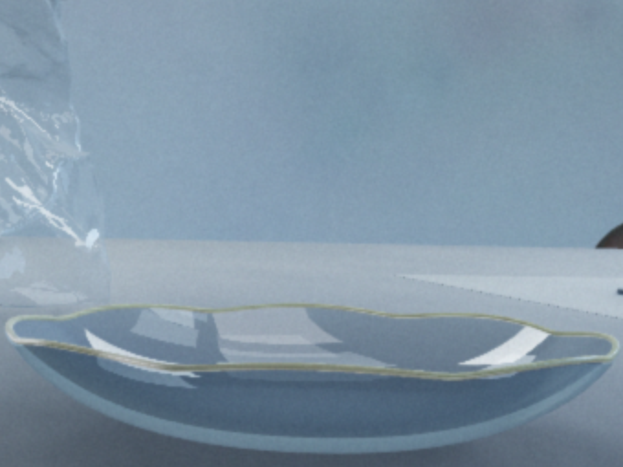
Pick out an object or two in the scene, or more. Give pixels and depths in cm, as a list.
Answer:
- clear glass dish (303, 385): 24.5 cm

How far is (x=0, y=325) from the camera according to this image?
57.6cm

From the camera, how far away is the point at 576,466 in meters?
0.293

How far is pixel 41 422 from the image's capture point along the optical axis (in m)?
0.325

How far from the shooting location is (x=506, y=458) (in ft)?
0.979

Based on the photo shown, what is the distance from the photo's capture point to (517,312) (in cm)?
74.8

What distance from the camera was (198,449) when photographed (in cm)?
29.6
